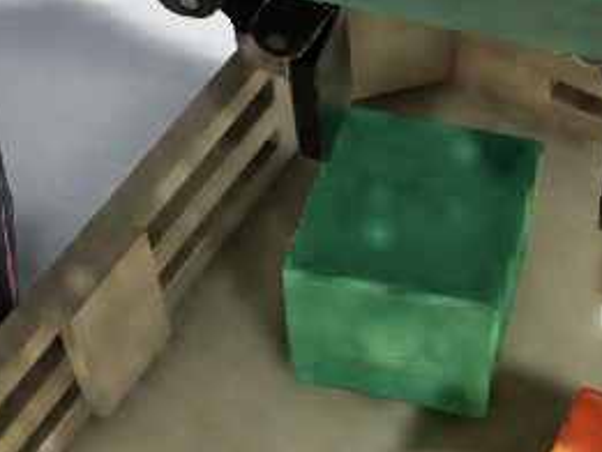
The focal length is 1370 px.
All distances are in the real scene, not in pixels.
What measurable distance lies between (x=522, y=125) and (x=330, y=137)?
0.118m

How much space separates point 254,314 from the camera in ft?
1.249

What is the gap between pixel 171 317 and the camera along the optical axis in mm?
382

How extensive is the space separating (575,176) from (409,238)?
0.303 feet

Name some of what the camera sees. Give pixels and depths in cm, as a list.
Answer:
- green cube [390, 254]: 32.9 cm

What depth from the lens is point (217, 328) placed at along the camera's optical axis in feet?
1.243

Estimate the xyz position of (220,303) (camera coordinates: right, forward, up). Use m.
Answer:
(-0.022, 0.384, -0.021)

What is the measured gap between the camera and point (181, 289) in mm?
383

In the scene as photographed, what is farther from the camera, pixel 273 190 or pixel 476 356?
pixel 273 190

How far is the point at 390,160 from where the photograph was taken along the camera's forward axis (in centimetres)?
34.6

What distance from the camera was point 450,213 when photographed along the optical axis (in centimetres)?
33.3

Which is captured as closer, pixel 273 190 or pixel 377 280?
pixel 377 280

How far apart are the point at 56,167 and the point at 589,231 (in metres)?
0.161

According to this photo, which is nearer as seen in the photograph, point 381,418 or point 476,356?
point 476,356

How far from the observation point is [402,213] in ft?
1.096

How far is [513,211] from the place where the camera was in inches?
13.05

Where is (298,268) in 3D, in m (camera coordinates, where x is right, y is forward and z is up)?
(-0.001, 0.324, -0.010)
